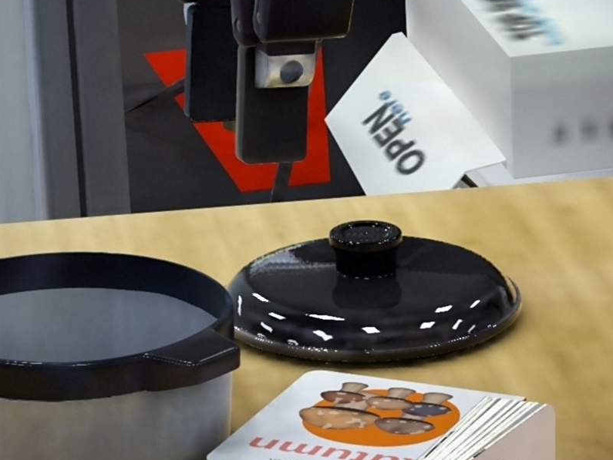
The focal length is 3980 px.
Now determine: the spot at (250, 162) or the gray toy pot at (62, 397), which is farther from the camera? gray toy pot at (62, 397)
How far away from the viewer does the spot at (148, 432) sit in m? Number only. 1.47
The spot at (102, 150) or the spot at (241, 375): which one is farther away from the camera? spot at (102, 150)
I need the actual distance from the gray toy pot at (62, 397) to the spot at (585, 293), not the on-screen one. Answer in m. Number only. 0.30
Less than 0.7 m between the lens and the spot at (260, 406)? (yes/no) no
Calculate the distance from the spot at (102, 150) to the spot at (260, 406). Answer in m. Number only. 0.78
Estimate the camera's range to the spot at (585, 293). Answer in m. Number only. 1.67
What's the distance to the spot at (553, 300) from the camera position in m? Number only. 1.66
